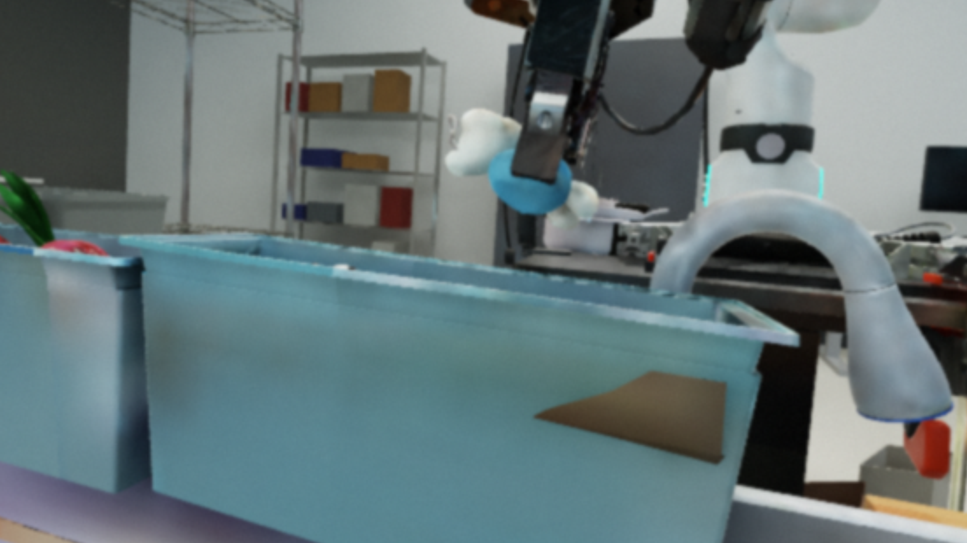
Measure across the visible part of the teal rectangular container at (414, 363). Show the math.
Physical size ≈ 24.3 cm
Edges: (144, 300), (735, 487)
Size in the image = √((735 − 144)² + (487 − 300)²) = 620 px
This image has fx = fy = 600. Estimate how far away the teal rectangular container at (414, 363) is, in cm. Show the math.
Depth = focal length × physical size / size in the image = 600 × 24.3 / 620 = 23.5 cm
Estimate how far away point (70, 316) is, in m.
0.288
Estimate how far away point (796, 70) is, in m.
0.832
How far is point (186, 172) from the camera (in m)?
2.049
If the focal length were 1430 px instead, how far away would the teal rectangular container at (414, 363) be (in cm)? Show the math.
Depth = focal length × physical size / size in the image = 1430 × 24.3 / 620 = 56.0 cm
